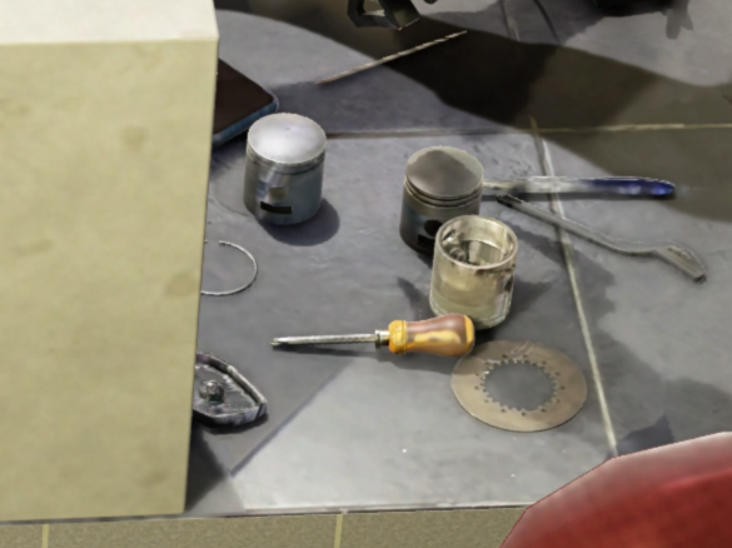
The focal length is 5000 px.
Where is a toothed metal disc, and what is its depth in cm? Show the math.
Location: (569, 407)
Edge pixels: (452, 385), (586, 385)
Apparent span = 586 - 452 = 134 px
Physical span ≈ 9.7 cm
Depth = focal length × physical span / apparent span = 5000 × 9.7 / 134 = 361.9 cm
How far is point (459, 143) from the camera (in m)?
3.785
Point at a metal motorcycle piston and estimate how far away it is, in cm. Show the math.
Location: (449, 194)
Edge pixels: (402, 197), (480, 206)
Apparent span = √((480 - 402)² + (206 - 197)²) = 79 px
Physical span ≈ 5.7 cm
Depth = focal length × physical span / apparent span = 5000 × 5.7 / 79 = 360.8 cm
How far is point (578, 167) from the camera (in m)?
3.775
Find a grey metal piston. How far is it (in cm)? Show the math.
Location: (295, 154)
Edge pixels: (280, 223), (288, 114)
Apparent span = √((288 - 280)² + (223 - 114)²) = 109 px
Physical span ≈ 8.1 cm
Depth = focal length × physical span / apparent span = 5000 × 8.1 / 109 = 371.6 cm
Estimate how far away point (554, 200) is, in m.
3.741
